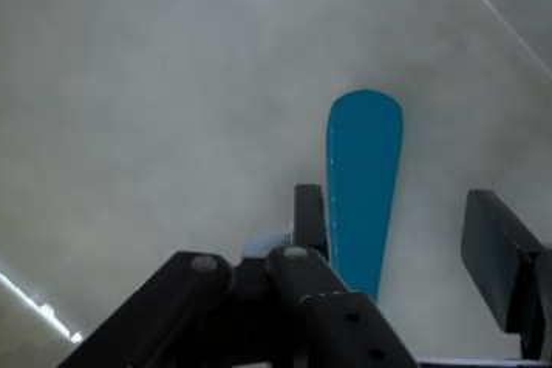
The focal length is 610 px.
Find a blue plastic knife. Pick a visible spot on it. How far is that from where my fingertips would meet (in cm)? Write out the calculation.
Where the fingertips would meet: pixel (391, 217), depth ≈ 17.2 cm
Blue plastic knife: pixel (359, 201), depth ≈ 19.2 cm
Forward = object depth - fingertip depth = 19.2 - 17.2 = 2.0 cm
Right of the fingertips ≈ -0.6 cm
Down from the fingertips ≈ -0.3 cm
Total distance = sqrt(forward^2 + right^2 + down^2) = sqrt(2.0^2 + (-0.6)^2 + (-0.3)^2) = 2.1 cm
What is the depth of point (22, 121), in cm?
19.0
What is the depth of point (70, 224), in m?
0.20
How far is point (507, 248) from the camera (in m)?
0.14
